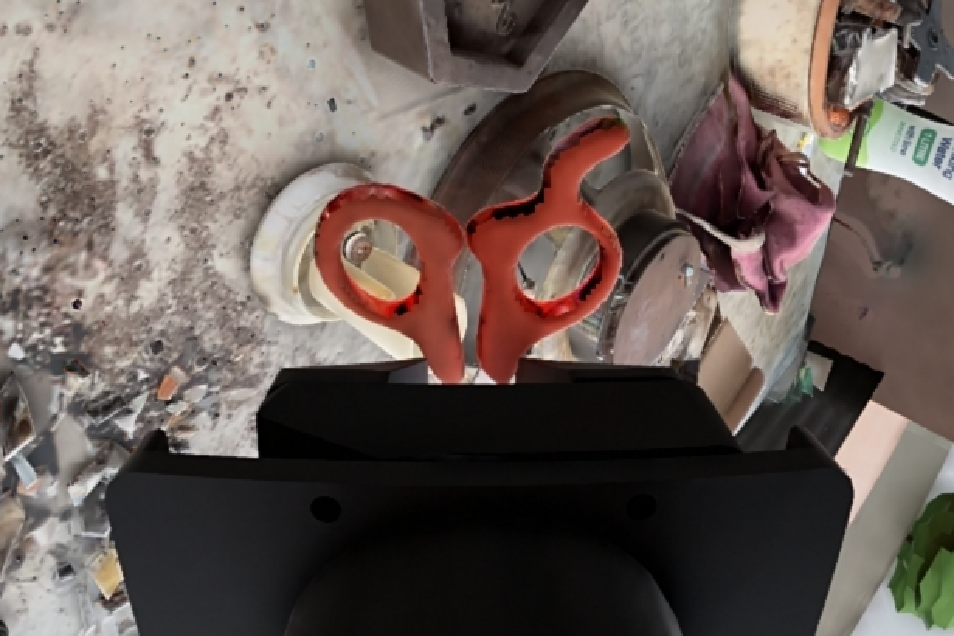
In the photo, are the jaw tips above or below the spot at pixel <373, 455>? above
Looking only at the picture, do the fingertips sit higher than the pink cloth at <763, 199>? no
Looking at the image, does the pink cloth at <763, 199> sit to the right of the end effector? yes
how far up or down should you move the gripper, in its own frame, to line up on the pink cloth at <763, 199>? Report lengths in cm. down by 2.1 cm
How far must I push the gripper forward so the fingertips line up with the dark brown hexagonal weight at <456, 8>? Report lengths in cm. approx. 12.4 cm
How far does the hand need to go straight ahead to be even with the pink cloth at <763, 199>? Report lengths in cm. approx. 34.8 cm
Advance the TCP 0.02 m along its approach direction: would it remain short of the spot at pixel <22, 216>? yes
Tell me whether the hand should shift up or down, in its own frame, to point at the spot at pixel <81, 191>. up
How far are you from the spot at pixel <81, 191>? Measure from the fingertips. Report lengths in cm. approx. 14.7 cm
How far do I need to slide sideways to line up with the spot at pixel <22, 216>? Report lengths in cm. left by 14.6 cm
